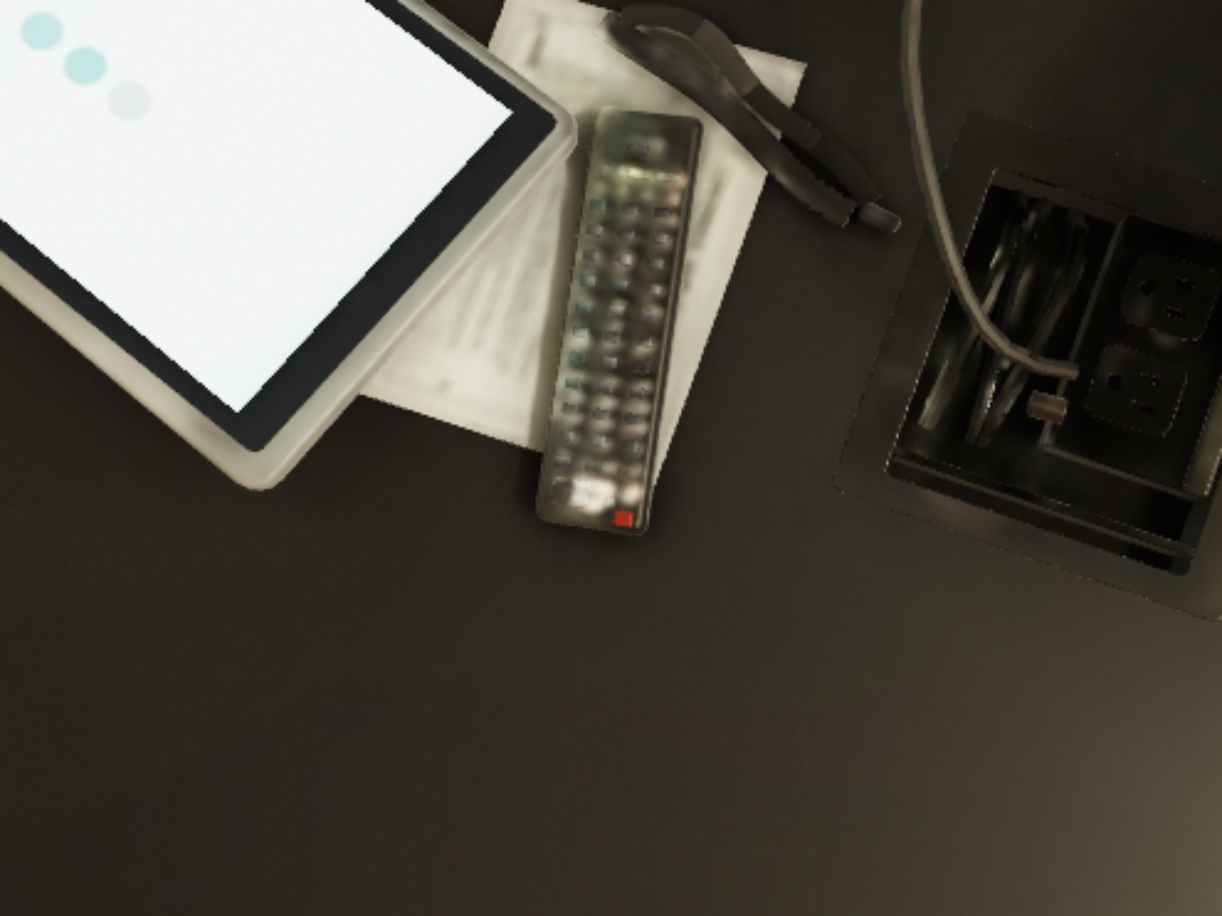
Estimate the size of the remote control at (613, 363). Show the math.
Physical size: about 17.4 cm
Opposite edges: (589, 528), (650, 111)
Size in the image = sqrt((650 - 589)^2 + (528 - 111)^2) = 421 px
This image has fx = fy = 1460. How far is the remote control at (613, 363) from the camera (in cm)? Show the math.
Distance from the camera = focal length * physical size / size in the image = 1460 * 17.4 / 421 = 60.3 cm
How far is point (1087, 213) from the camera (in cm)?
61.8
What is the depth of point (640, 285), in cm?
60.2
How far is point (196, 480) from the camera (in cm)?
64.7
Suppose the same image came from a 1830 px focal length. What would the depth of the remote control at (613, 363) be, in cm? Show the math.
Distance from the camera = focal length * physical size / size in the image = 1830 * 17.4 / 421 = 75.6 cm
